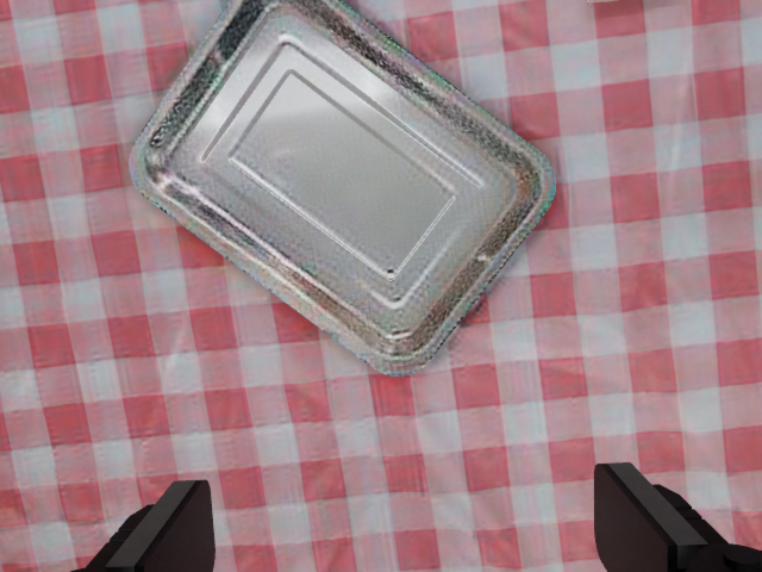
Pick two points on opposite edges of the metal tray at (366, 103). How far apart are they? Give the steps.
Real size ≈ 25.3 cm
Edges: (190, 59), (489, 283)
Size in pixels = √((489 − 190)² + (283 − 59)²) = 374 px
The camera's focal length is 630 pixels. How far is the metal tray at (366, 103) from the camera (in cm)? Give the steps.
Depth = focal length × real size / size in pixels = 630 × 25.3 / 374 = 42.6 cm
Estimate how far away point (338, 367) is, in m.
0.46
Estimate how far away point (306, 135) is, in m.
0.44
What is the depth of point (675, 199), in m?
0.43
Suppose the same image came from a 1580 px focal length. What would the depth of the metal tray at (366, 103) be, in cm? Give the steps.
Depth = focal length × real size / size in pixels = 1580 × 25.3 / 374 = 106.9 cm
